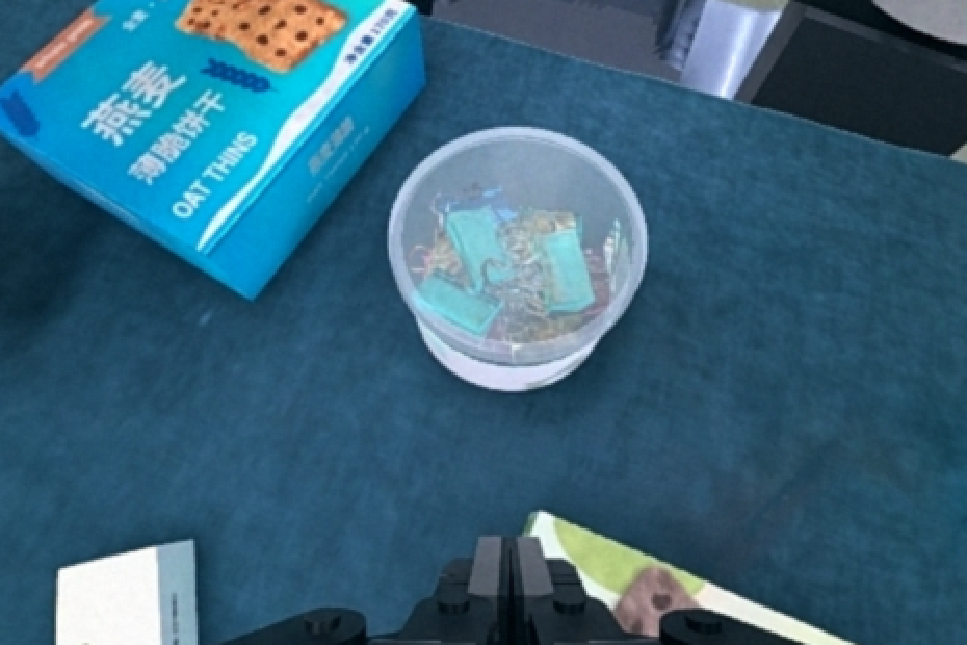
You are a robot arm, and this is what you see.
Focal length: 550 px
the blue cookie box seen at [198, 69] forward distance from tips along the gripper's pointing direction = 12 cm
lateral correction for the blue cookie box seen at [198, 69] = Left
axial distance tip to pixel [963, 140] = 24 cm
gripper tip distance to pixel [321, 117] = 22 cm
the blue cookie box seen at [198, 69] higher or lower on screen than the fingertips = Higher
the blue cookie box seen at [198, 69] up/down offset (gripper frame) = 19 cm up
